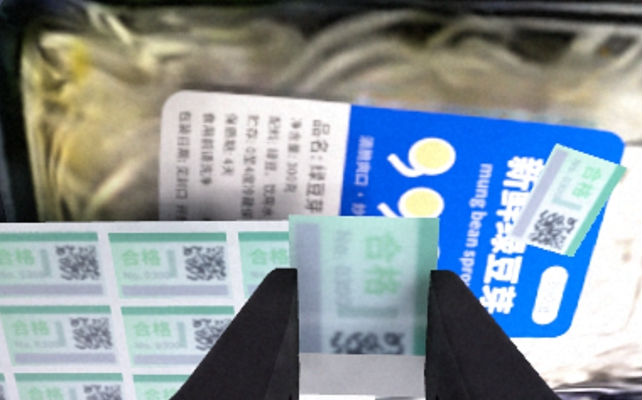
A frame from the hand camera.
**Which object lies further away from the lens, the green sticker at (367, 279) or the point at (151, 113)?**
My answer is the point at (151, 113).

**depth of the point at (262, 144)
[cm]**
It's 21.5 cm away.

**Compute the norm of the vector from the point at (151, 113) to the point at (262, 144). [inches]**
approx 1.0 in

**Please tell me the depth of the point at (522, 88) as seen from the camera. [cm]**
Close to 20.6 cm.

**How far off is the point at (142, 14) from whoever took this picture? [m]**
It's 0.210 m away.

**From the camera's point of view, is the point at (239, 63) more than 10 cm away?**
yes

